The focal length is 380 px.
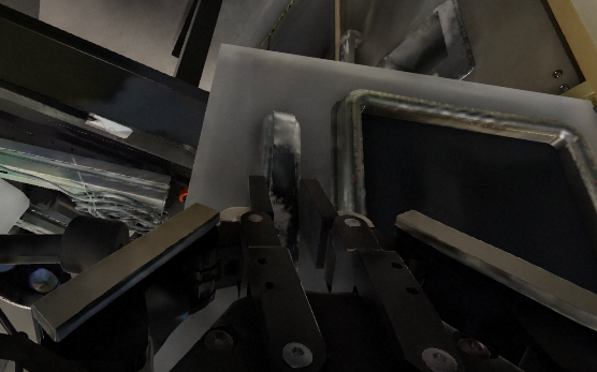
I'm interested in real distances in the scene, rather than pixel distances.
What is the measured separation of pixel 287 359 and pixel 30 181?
0.499 meters

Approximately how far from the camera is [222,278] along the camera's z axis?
0.403 ft

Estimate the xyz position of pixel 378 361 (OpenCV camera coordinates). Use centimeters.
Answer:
(1.4, 3.4, 8.2)

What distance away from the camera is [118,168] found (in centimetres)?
44.7

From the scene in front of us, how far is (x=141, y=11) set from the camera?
1035 mm

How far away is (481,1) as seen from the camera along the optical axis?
0.428 metres

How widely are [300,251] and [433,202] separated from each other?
0.270 feet

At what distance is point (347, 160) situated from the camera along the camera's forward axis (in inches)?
8.54

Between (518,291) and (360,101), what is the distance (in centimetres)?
15.4

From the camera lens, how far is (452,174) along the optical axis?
0.245m

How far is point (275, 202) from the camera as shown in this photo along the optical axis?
167 mm

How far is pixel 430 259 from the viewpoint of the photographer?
121 millimetres

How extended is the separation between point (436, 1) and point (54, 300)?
52.8 cm

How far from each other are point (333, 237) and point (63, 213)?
515 mm

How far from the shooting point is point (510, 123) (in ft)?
0.859

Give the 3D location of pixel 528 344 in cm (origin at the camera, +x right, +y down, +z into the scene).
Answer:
(4.8, 3.4, 10.0)

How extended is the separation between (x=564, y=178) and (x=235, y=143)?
193mm

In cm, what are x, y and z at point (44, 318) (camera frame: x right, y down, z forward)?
(-5.0, 2.6, 6.6)
